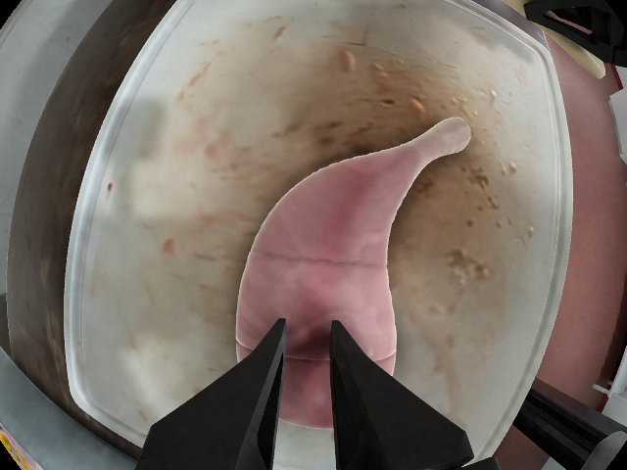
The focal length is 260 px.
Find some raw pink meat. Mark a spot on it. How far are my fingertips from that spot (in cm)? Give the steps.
Where the fingertips would meet: pixel (308, 329), depth: about 10.9 cm
Raw pink meat: pixel (352, 216), depth: about 11.3 cm
Forward = object depth - fingertip depth = 11.3 - 10.9 = 0.4 cm
Right of the fingertips: about 1.9 cm
Down from the fingertips: about -5.0 cm
Total distance = sqrt(forward^2 + right^2 + down^2) = sqrt(0.4^2 + 1.9^2 + (-5.0)^2) = 5.4 cm
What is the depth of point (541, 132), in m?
0.15
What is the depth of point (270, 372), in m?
0.07
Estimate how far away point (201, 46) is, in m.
0.15
